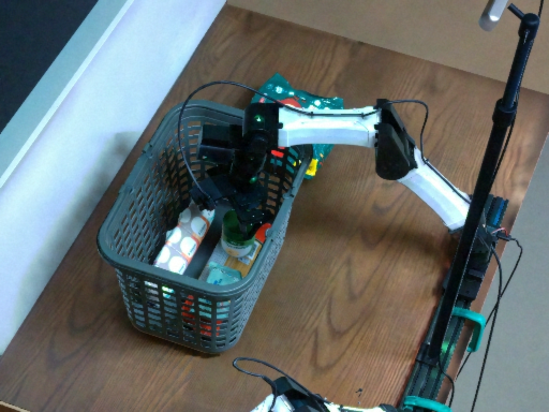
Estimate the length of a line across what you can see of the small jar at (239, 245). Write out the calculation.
Actual size ≈ 6.4 cm
Edge pixels: (221, 241), (252, 248)
Apparent size = √((252 − 221)² + (248 − 241)²) = 32 px
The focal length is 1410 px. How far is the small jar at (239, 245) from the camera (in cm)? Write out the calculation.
Distance from the camera = focal length × actual size ÷ apparent size = 1410 × 6.4 ÷ 32 = 282.0 cm
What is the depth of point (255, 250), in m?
2.810
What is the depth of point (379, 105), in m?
2.545
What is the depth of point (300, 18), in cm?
331.3
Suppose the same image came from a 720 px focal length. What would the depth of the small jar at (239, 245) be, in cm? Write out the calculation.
Distance from the camera = focal length × actual size ÷ apparent size = 720 × 6.4 ÷ 32 = 144.0 cm
